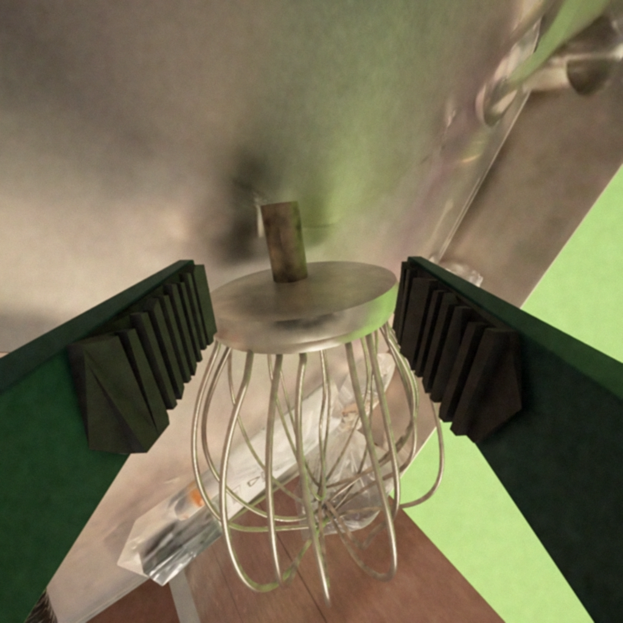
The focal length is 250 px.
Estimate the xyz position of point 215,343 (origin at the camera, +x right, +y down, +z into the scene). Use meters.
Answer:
(-0.055, 0.018, 0.144)

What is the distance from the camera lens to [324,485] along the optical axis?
271 mm

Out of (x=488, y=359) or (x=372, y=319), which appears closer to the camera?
(x=488, y=359)

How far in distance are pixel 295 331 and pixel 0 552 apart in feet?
0.291

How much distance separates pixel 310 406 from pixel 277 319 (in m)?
0.287

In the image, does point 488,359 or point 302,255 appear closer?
point 488,359

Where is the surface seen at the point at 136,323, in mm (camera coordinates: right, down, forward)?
(-30, 2, 44)

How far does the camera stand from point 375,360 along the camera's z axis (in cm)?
13.3

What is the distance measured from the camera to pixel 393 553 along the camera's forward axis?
13.9 cm

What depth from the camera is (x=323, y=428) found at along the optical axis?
1.430 feet

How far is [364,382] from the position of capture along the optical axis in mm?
427

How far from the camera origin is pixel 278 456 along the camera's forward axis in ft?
1.232

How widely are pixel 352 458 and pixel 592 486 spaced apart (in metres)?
0.536

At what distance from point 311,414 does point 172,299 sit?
35.7 centimetres

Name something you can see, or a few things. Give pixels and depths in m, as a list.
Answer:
- wire whisk (317, 318): 0.110 m
- plastic parts bag (158, 556): 0.277 m

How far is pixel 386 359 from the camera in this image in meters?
0.448

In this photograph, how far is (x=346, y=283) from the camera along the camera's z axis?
5.64 inches

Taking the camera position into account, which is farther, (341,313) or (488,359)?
(341,313)
